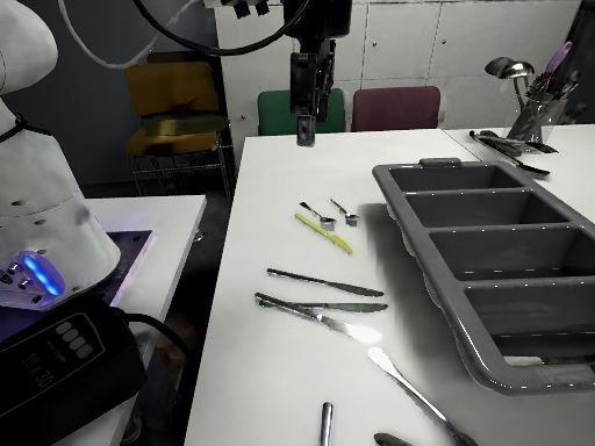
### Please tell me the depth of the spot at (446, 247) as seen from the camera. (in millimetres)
537

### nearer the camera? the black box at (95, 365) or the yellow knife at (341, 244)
black box

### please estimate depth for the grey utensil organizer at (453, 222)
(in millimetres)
654

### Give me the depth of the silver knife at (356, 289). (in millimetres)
551

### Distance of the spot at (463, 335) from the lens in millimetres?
362

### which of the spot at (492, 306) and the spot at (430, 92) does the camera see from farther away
spot at (430, 92)

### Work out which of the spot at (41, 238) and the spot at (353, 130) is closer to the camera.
spot at (41, 238)

